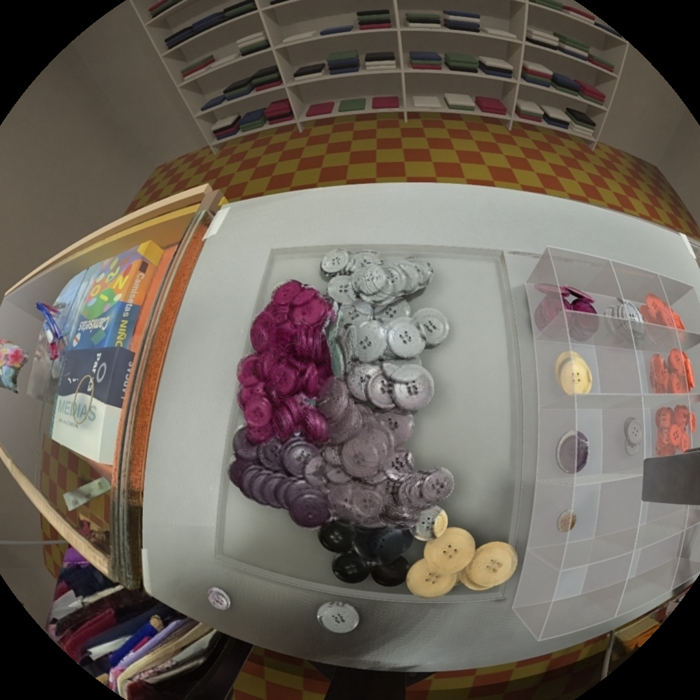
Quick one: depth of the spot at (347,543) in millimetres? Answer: 143 mm.
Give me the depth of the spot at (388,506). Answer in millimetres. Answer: 139 mm.
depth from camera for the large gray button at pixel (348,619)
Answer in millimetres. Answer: 124 mm.
